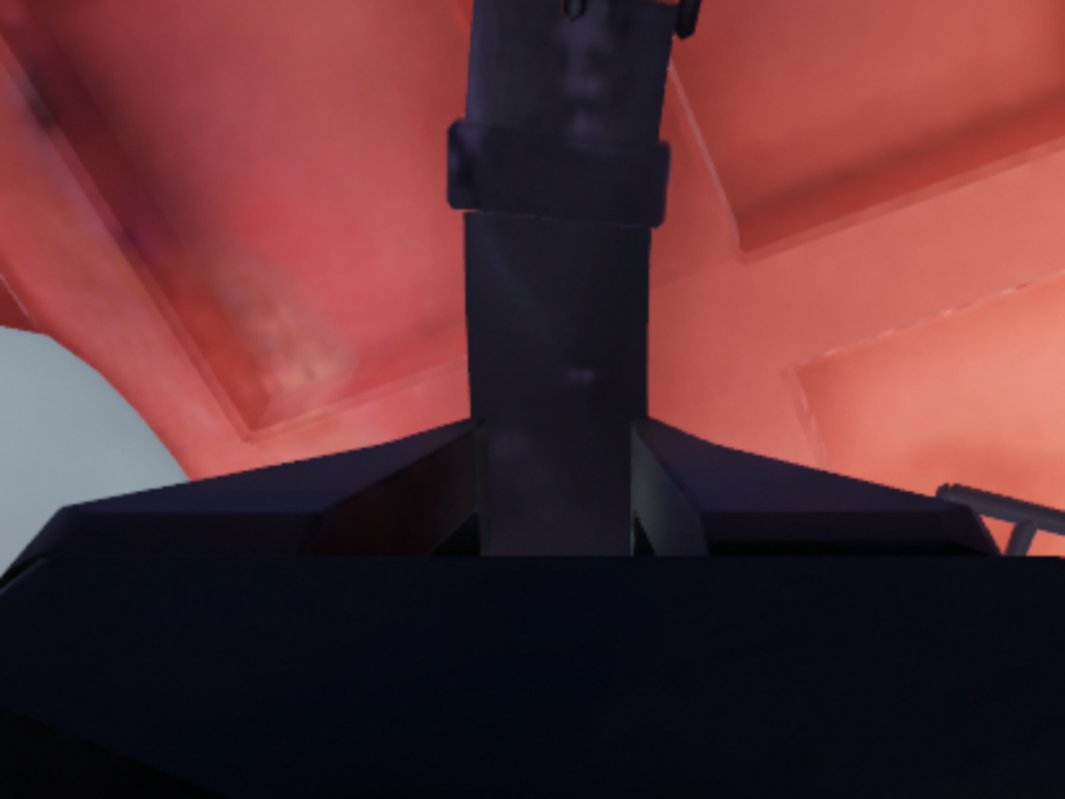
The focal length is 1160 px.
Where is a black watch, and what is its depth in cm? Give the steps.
Pixel: (585, 109)
Edge pixels: (447, 185), (666, 217)
Size in pixels = √((666 - 447)² + (217 - 185)²) = 221 px
True size ≈ 2.5 cm
Depth = focal length · true size / size in pixels = 1160 · 2.5 / 221 = 13.1 cm
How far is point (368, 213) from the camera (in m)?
0.161
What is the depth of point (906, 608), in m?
0.067
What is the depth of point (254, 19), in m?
0.150
